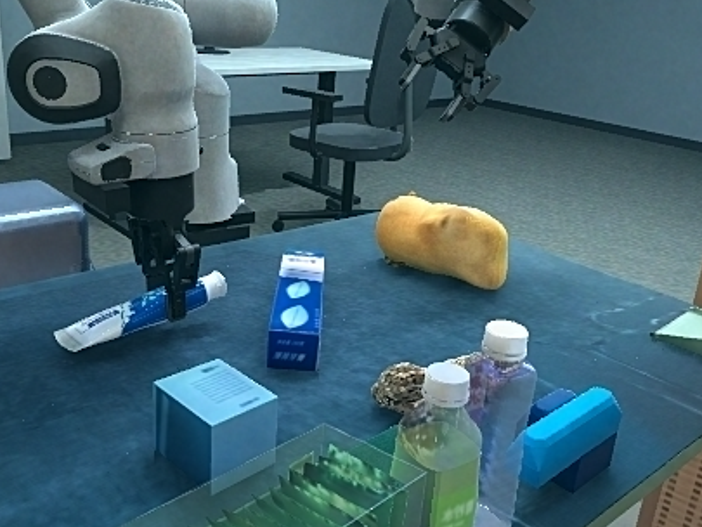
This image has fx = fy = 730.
- How do the clear bottle at pixel x=455, y=437 and the blue toy block at pixel x=565, y=455 compare, which is closer to the camera?
- The clear bottle.
- What's the distance from my viewpoint to the toothpaste tube at pixel x=129, y=316 (millimeters)?
- Around 796 mm.
- What's the camera depth reading for the point at x=155, y=210 (millimeters)?
- Around 757 mm.
- Camera-to-point at x=212, y=455 range (millimeters)?
- Around 587 mm.
- Okay, the point at x=491, y=233 versus the point at x=196, y=422: which one's closer to the camera?
- The point at x=196, y=422.
- Does the point at x=189, y=380 appear closer to the camera than the point at x=475, y=482 in this picture?
- No.
- How far does the point at x=134, y=141 lie from the point of view of this shot (millimeters)?
- Around 722 mm.
